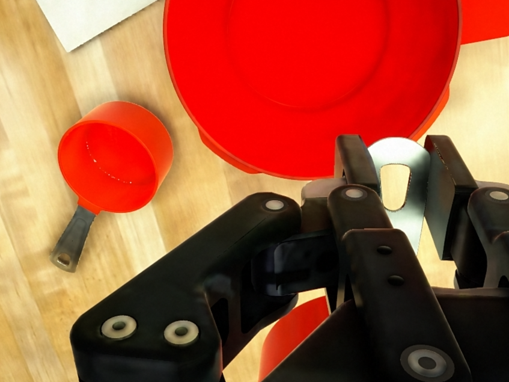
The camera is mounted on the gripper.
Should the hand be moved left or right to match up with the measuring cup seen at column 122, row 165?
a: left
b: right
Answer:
a
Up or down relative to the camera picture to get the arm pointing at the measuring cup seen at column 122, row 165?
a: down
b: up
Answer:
a
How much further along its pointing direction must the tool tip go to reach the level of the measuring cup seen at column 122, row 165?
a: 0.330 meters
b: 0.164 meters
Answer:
b
